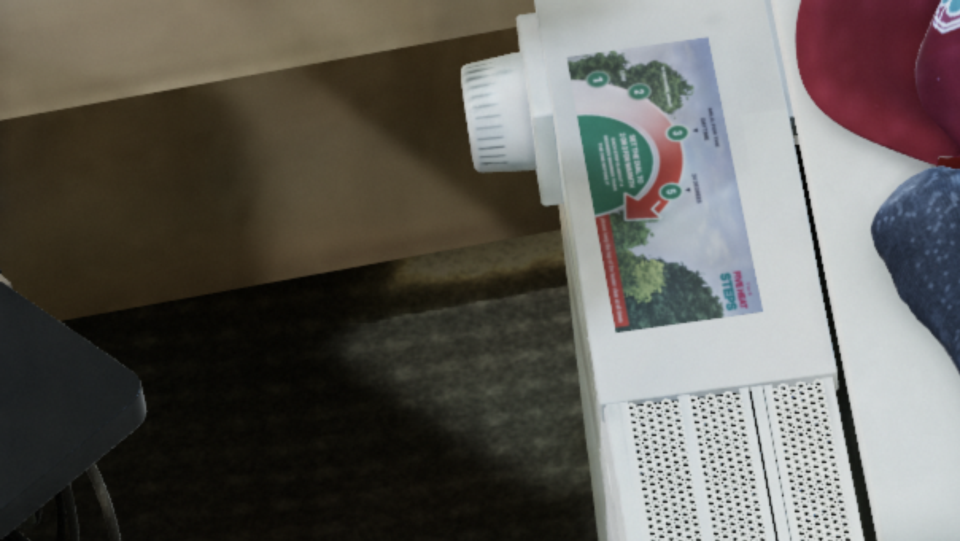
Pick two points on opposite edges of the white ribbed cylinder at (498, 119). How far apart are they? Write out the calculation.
True size ≈ 6.1 cm
Edges: (490, 58), (506, 171)
Apparent size = √((506 - 490)² + (171 - 58)²) = 114 px
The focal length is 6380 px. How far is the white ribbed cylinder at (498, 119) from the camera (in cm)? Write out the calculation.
Depth = focal length × true size / apparent size = 6380 × 6.1 / 114 = 341.4 cm
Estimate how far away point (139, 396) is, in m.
3.085
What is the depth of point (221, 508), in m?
4.009
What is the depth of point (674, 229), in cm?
331.8
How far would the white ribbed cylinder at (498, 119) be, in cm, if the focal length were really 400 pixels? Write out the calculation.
Depth = focal length × true size / apparent size = 400 × 6.1 / 114 = 21.4 cm
